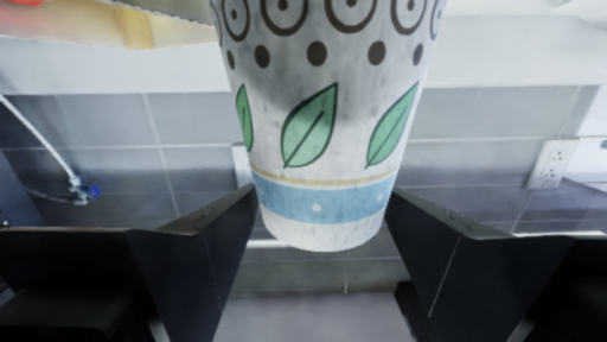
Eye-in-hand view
distance camera to the surface at column 473, row 232 ... 6 centimeters
the surface at column 398, row 154 distance from viewpoint ... 7 centimeters
the surface at column 223, row 208 z distance from camera ... 8 centimeters
lens-to-surface at column 600, row 192 distance ... 49 centimeters
the surface at column 587, row 177 camera range ... 47 centimeters
est. distance the surface at column 600, row 192 to the surface at column 398, row 154 ... 78 centimeters
